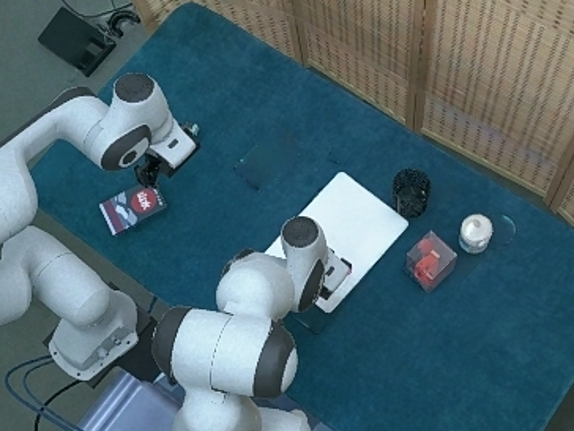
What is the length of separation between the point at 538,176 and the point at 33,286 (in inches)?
65.77

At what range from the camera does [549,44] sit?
6.634 feet

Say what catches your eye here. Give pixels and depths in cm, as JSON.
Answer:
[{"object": "black mesh pen cup", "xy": [406, 196], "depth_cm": 198.2}, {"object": "clear box", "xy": [431, 261], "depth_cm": 180.9}]

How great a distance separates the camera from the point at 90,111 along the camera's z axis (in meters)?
1.468

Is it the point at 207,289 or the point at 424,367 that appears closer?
the point at 424,367

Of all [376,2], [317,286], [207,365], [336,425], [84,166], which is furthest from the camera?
[376,2]

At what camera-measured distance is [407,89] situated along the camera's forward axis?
261.5cm

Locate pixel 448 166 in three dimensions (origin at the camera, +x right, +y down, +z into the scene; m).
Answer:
(0.400, -0.121, 2.002)

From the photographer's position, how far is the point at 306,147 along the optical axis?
6.779ft

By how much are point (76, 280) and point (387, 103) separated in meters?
1.544

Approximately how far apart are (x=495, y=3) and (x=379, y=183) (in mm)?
534

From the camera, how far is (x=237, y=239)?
199.2cm

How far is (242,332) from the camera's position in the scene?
117.1 centimetres

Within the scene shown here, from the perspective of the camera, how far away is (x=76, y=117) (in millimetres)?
1466

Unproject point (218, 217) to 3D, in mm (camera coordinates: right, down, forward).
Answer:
(-170, 4, 2021)

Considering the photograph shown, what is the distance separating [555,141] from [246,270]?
1448 millimetres

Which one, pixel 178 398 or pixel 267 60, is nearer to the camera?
pixel 178 398

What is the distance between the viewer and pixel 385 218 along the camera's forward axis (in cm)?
196.5
